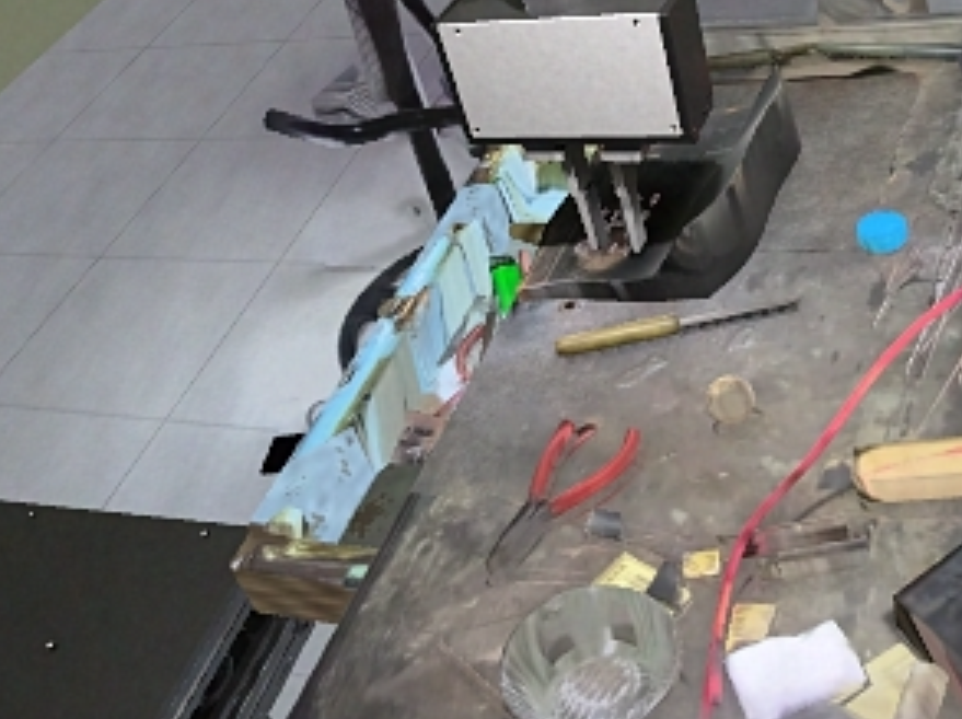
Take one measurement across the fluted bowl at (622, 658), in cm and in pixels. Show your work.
Real size ≈ 8.9 cm
Edge pixels: (499, 661), (682, 661)
Apparent size = 682 − 499 = 183 px
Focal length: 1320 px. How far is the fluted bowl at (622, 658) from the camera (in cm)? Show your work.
Distance from the camera = focal length × real size ÷ apparent size = 1320 × 8.9 ÷ 183 = 64.2 cm
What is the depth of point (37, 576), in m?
1.239
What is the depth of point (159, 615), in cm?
116.2
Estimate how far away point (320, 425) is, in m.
0.899
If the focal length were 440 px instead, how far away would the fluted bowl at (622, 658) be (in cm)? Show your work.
Distance from the camera = focal length × real size ÷ apparent size = 440 × 8.9 ÷ 183 = 21.4 cm
